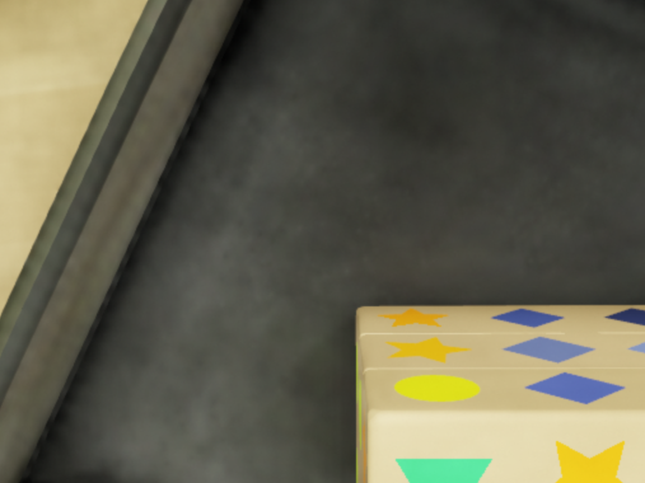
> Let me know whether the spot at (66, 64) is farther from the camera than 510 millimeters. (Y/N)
N.
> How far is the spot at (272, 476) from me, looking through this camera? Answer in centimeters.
Around 20.7 centimeters.
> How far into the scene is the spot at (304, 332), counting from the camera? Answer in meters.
Maybe 0.201 meters.
